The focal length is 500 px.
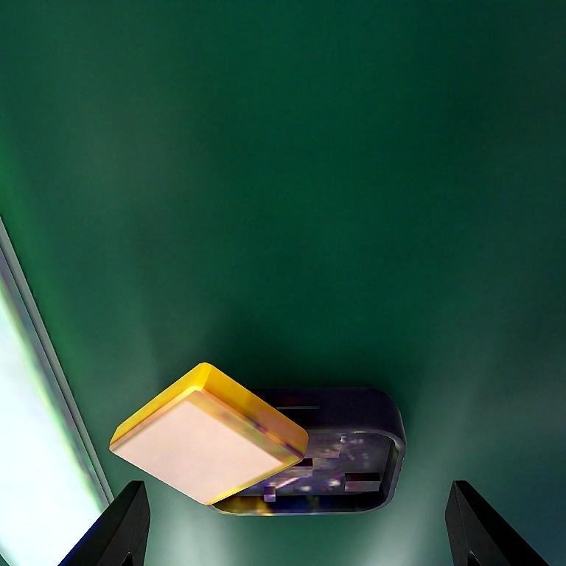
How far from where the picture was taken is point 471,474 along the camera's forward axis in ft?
0.493

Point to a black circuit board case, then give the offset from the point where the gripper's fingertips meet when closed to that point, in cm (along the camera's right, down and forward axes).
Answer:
(225, 428), offset (-1.4, -2.6, -3.2)

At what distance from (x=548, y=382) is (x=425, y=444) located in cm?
3.7

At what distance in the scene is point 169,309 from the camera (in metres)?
0.106

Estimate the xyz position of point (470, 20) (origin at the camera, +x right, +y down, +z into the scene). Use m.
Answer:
(0.026, -0.037, 0.070)

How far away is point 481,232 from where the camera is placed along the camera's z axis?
0.307 ft

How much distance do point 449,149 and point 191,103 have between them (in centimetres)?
4.2

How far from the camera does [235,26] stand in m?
0.070

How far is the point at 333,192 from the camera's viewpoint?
8.8 cm

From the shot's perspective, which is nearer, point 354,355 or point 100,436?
point 354,355

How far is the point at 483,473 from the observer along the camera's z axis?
0.492 ft

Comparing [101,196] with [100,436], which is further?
[100,436]

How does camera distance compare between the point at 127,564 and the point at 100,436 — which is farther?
the point at 100,436

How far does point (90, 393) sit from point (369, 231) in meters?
0.080

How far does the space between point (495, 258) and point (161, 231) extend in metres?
0.064

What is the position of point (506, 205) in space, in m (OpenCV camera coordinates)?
(0.040, -0.014, 0.090)

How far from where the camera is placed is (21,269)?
0.098 meters

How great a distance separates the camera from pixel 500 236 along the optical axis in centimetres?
9.4
